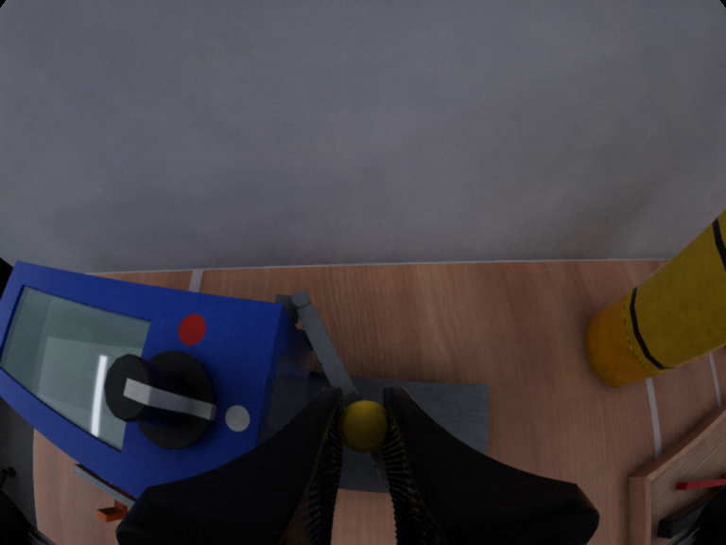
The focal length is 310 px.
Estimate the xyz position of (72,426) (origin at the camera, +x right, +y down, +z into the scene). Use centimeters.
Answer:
(-13.9, 7.3, 8.8)

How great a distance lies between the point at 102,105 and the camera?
110 millimetres

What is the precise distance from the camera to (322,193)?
7.60 inches

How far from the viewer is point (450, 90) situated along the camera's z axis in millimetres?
128

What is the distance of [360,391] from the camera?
18.1 centimetres

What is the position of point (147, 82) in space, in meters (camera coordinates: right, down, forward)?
(-0.107, -0.095, 0.108)

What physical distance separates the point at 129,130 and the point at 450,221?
225 mm

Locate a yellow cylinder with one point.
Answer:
[613,362]

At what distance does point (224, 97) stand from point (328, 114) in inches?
2.12

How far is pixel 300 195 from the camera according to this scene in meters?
0.19

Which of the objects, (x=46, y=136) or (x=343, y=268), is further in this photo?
(x=343, y=268)

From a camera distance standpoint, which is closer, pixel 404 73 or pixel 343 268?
pixel 404 73

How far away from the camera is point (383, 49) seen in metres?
0.11

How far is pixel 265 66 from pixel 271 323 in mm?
113

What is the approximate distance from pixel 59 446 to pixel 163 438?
3.04 inches

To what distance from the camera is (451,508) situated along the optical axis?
0.03m

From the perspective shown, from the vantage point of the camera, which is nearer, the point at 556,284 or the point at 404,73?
the point at 404,73

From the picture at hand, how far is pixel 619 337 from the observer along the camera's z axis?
18.4 centimetres
